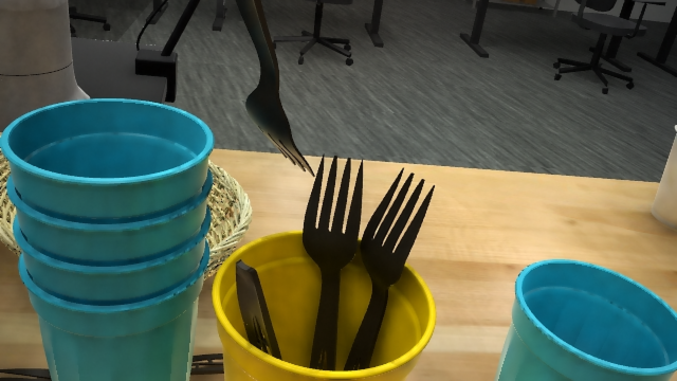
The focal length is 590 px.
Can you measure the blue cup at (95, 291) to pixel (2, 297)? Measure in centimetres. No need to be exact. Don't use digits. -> twenty-one centimetres
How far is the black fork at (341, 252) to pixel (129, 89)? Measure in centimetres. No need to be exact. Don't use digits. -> eighty-four centimetres
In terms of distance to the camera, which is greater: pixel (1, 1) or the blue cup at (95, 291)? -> pixel (1, 1)
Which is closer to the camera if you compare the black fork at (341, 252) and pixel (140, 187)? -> pixel (140, 187)
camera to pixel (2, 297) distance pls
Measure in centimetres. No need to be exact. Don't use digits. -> thirty-eight centimetres
